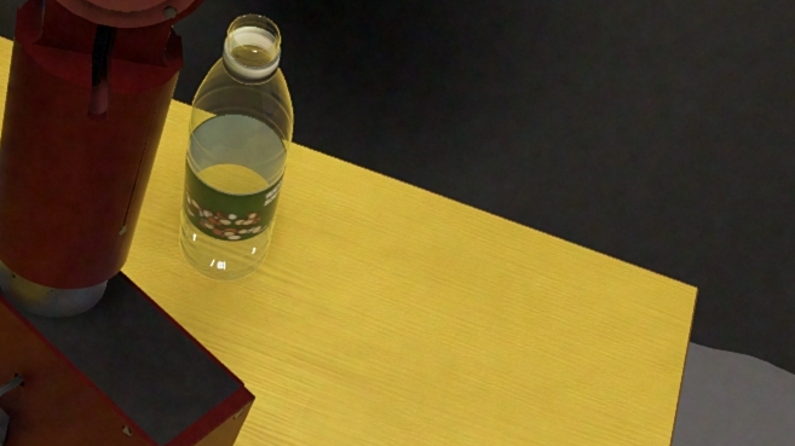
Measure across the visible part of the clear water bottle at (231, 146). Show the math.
Actual size ≈ 6.1 cm
Opposite edges: (187, 140), (287, 155)
Size in the image = √((287 - 187)² + (155 - 140)²) = 101 px
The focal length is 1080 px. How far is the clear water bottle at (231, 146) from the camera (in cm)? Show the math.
Depth = focal length × actual size / size in the image = 1080 × 6.1 / 101 = 65.2 cm
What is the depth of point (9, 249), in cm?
34.2
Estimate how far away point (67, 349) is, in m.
0.361
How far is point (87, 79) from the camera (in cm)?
29.1
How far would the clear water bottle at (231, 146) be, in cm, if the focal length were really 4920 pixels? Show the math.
Depth = focal length × actual size / size in the image = 4920 × 6.1 / 101 = 297.1 cm
